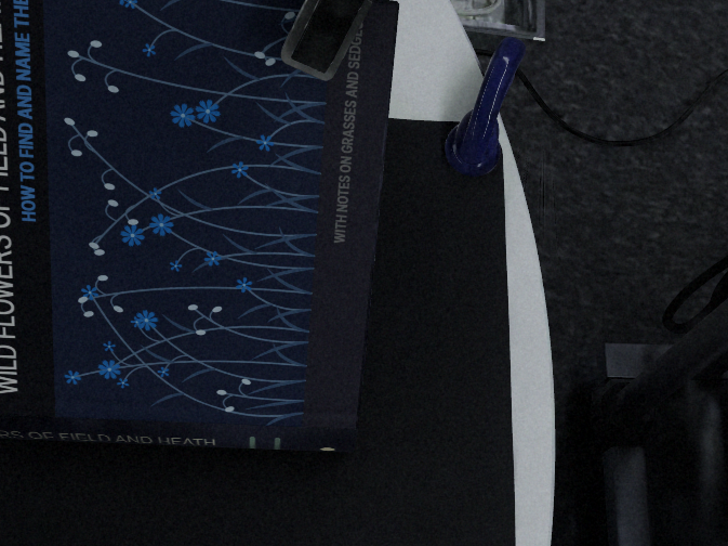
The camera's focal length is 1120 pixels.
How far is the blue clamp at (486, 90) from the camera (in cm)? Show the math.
Real size ≈ 8.3 cm
Edges: (466, 175), (498, 43)
Apparent size = sqrt((498 - 466)^2 + (175 - 43)^2) = 136 px
Depth = focal length * real size / apparent size = 1120 * 8.3 / 136 = 68.4 cm
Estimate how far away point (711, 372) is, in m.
1.33
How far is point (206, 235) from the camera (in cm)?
48.8
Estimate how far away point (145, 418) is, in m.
0.52
